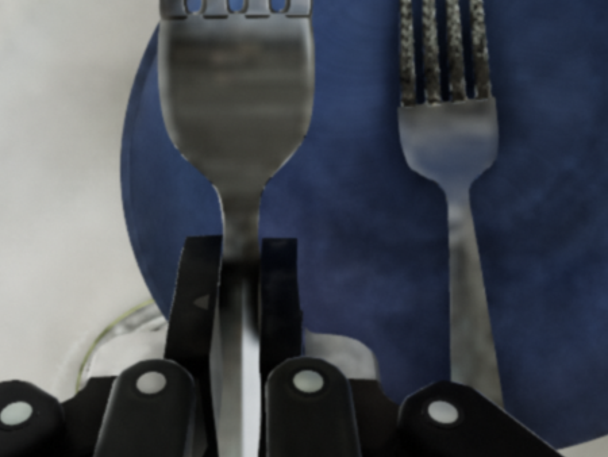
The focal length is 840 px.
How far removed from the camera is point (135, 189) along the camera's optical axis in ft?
0.670

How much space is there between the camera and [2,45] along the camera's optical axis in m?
0.254

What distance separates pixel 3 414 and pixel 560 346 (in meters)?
0.190

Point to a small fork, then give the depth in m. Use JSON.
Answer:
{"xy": [449, 138], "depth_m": 0.246}

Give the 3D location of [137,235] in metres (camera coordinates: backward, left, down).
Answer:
(-0.207, 0.041, 0.002)

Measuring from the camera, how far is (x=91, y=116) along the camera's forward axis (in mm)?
266

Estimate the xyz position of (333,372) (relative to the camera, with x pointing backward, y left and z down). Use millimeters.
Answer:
(-123, -4, 21)

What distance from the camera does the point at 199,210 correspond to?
243 millimetres

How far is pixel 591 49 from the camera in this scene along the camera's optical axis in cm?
24.6

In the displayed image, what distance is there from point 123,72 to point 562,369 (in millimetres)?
161

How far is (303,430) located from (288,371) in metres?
0.012

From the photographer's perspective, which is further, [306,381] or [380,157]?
[380,157]

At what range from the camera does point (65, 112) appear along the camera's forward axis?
0.265 m

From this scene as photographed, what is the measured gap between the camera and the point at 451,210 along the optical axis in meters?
0.238

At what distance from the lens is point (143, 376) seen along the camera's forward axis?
4.71 inches

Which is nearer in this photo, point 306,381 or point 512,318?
point 306,381

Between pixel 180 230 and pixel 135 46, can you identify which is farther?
pixel 135 46
